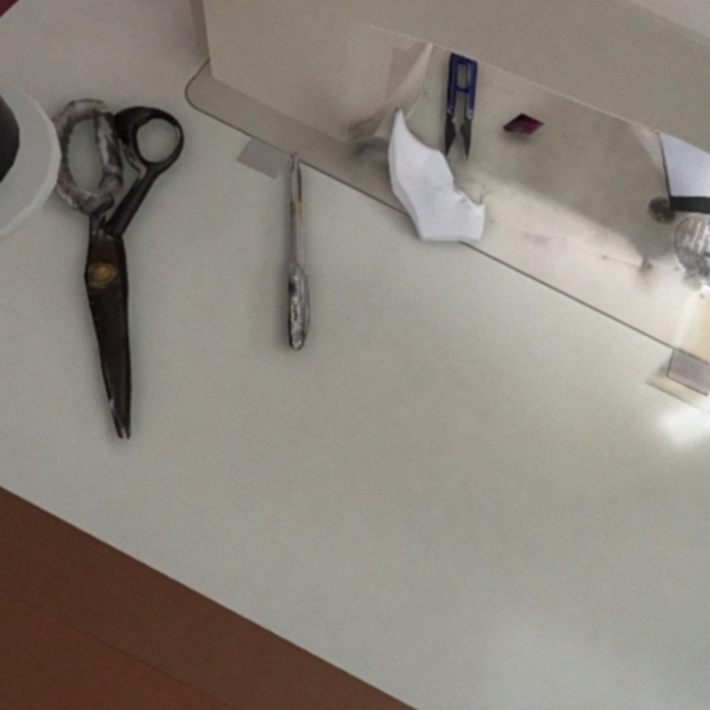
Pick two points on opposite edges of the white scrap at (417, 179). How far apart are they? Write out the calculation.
True size ≈ 9.1 cm
Edges: (389, 146), (469, 241)
Size in pixels = sqrt((469 - 389)^2 + (241 - 146)^2) = 124 px
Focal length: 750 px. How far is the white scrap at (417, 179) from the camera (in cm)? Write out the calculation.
Depth = focal length * true size / size in pixels = 750 * 9.1 / 124 = 55.0 cm
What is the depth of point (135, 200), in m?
0.502
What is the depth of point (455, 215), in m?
0.538
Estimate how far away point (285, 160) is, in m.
0.547
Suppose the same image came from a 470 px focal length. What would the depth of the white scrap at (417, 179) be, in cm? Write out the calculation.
Depth = focal length * true size / size in pixels = 470 * 9.1 / 124 = 34.5 cm
